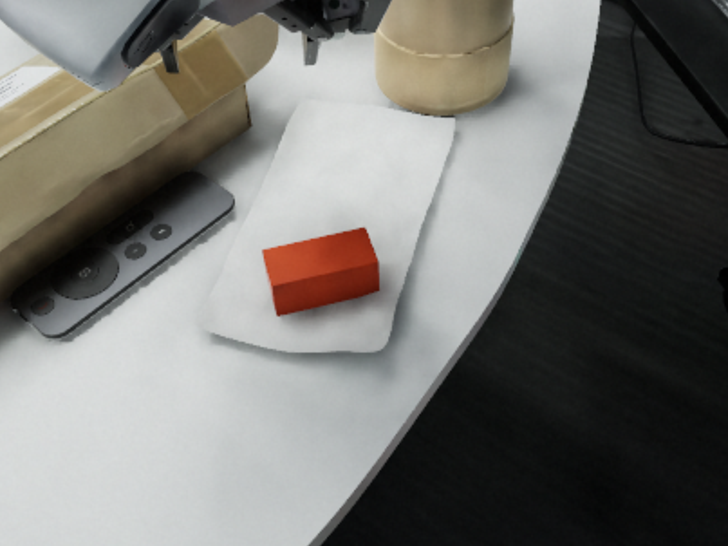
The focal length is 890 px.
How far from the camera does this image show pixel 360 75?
0.634 meters

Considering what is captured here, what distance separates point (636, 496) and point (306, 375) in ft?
3.016

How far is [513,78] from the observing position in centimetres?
62.5

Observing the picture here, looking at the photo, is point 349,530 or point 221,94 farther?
point 349,530

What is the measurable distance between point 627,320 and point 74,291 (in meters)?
1.117

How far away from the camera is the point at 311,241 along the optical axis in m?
0.487

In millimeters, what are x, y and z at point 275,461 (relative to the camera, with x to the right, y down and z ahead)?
(-43, 93, 437)

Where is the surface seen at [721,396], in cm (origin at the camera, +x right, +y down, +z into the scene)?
(53.9, 18.6, 134.9)

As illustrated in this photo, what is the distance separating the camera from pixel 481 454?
4.262 ft

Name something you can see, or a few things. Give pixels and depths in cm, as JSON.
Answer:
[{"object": "dark grey remote control", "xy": [82, 273], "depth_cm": 51.0}, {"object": "long red block", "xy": [304, 270], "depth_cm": 47.4}, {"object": "white napkin", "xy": [378, 150], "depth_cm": 57.5}]

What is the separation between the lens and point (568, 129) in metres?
0.589

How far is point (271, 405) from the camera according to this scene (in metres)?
0.458

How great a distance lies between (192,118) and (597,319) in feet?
3.414

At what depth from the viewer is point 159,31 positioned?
0.263 m

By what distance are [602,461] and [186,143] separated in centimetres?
92.9

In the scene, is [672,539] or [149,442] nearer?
[149,442]

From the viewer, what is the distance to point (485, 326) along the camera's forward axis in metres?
1.448

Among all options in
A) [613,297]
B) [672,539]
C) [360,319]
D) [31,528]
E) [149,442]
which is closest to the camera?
[31,528]
